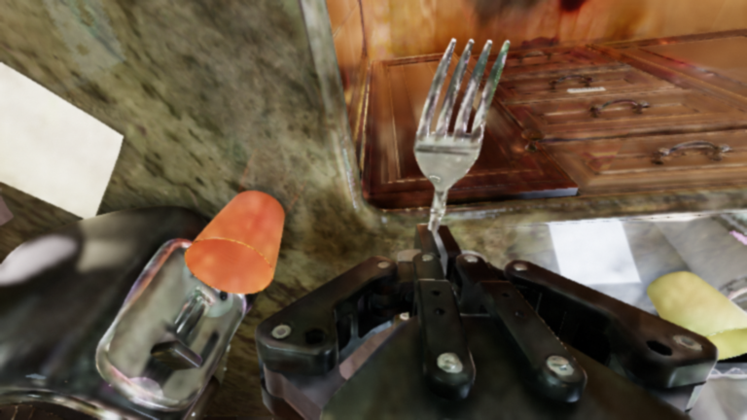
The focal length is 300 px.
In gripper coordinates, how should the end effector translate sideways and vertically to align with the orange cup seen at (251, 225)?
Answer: Move 0.142m to the left and 0.030m down.
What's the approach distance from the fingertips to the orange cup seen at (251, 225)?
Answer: I'd say 0.090m.
